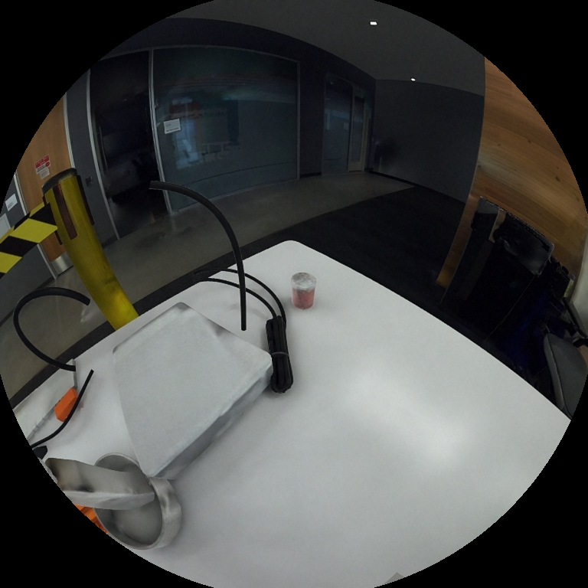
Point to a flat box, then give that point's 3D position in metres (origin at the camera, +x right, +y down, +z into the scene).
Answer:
(185, 398), at (-0.093, 0.089, 0.147)

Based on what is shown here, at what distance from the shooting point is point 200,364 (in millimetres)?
174

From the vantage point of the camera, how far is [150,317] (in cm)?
27.2

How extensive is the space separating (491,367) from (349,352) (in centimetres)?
23.1

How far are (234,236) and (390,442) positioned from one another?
0.759 feet

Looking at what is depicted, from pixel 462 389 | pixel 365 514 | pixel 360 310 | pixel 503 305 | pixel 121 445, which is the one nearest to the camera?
pixel 365 514

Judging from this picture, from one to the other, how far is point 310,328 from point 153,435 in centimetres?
21.4

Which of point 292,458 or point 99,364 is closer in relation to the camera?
point 292,458

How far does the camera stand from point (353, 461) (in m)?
0.144

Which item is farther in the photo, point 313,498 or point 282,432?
point 282,432

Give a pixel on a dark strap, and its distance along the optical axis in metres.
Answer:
(90, 374), 0.172 metres

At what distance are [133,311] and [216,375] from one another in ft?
1.097

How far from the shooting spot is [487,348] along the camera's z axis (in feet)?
3.199

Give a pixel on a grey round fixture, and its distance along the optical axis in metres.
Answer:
(164, 493), 0.092 metres

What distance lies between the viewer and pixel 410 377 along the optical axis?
206 mm

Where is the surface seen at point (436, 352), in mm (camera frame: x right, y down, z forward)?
(190, 78, 228)

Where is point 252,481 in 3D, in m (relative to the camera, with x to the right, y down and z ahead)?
(-0.037, 0.165, 0.130)

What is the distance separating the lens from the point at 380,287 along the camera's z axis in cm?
32.8

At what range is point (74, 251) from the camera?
0.205m

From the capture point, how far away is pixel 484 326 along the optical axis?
3.294 ft
